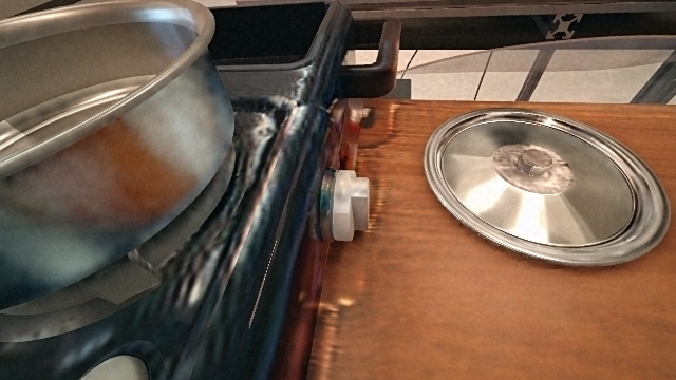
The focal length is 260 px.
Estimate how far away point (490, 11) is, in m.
0.232
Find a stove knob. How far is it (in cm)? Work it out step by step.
Position in the image: (350, 187)
Opposite edges: (350, 171), (350, 241)
Apparent size = 241 - 171 = 70 px
Physical size ~ 2.6 cm
Distance = focal length * physical size / apparent size = 260 * 2.6 / 70 = 9.7 cm
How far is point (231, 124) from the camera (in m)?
0.075
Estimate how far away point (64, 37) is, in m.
0.089
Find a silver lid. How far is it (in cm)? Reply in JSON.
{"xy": [580, 211], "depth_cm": 11.0}
